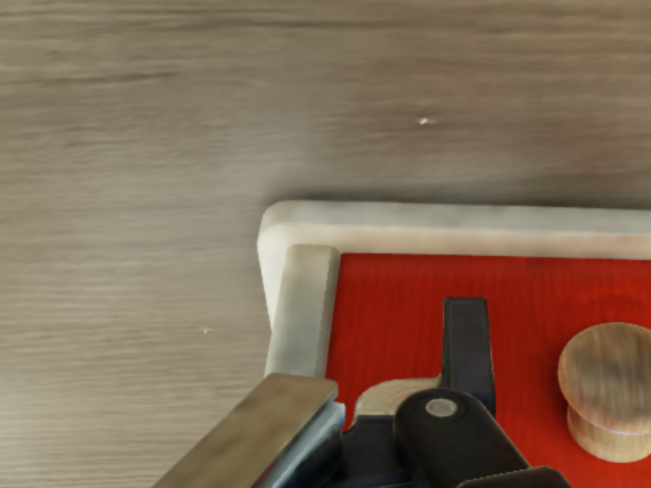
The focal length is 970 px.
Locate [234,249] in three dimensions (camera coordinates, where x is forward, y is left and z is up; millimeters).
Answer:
(235, 22, -2)

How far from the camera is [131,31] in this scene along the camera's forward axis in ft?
0.637

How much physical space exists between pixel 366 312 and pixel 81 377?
4.33 inches

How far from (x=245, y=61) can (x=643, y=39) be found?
77 mm

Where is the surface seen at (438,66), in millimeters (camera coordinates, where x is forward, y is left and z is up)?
(191, -22, 35)

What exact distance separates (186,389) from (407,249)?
0.312 feet

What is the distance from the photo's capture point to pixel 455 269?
8.29 inches

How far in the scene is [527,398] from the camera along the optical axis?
0.185 m

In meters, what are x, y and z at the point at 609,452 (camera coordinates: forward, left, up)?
(0.171, -0.052, -0.038)

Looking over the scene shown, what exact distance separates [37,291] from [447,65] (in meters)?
0.125

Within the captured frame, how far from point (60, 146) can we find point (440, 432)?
132 millimetres

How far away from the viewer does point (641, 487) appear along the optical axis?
0.556 ft

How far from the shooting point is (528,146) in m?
0.202

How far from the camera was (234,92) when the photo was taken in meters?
0.202

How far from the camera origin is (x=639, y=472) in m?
0.171

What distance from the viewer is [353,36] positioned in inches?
7.42

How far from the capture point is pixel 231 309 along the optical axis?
0.824 ft
